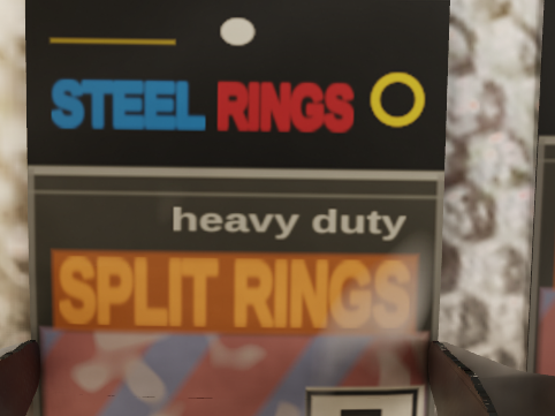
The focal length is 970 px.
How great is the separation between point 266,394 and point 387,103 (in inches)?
2.06

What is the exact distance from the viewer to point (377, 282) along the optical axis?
0.524 feet

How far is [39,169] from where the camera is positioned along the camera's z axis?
157mm

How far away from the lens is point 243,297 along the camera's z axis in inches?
6.29

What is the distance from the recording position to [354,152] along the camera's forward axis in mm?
157

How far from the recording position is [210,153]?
15.7 cm

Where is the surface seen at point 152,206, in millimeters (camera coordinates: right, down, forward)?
(-20, 0, 158)

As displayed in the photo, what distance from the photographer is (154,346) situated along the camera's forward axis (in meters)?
0.161

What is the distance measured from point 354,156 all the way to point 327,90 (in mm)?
12

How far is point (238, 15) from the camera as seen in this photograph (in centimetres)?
15.4

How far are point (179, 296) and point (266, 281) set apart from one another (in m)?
0.015

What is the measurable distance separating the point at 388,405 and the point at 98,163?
0.063 metres

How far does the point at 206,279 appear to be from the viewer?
0.159 meters

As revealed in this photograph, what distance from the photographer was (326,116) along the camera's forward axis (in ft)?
0.512

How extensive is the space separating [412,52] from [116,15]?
48mm

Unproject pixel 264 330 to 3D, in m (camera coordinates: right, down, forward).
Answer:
(-0.002, 0.020, 0.161)

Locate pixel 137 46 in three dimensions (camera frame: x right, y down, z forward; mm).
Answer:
(-22, -26, 154)

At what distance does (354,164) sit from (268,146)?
1.4cm
